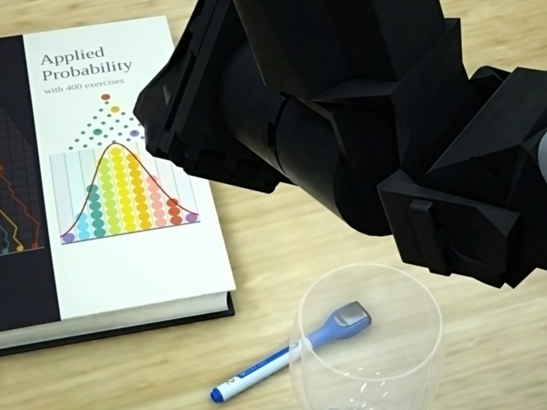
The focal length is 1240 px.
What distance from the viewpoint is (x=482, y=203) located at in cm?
42.6

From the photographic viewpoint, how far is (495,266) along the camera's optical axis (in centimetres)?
43.5

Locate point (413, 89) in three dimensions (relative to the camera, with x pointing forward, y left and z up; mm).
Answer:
(443, -50, 41)

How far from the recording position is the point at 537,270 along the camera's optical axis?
2.848ft

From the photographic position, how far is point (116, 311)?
81.0cm

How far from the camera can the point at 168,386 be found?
0.80 m

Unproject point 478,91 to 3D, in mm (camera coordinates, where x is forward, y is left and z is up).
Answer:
(484, -80, 44)

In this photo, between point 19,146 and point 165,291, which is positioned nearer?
point 165,291

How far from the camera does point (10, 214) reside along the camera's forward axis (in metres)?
0.85

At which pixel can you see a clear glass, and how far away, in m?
(336,349), 0.748 m

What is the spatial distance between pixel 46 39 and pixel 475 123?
59.0 cm

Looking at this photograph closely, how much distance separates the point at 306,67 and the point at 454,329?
423 mm

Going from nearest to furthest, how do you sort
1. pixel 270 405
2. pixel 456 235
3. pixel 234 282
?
pixel 456 235 → pixel 270 405 → pixel 234 282

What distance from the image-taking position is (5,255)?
32.70 inches

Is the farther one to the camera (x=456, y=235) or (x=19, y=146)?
(x=19, y=146)

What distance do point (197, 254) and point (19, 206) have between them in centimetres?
13.2

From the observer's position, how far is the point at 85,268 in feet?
2.70

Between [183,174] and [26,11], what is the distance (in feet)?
0.84

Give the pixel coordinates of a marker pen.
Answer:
(260, 370)
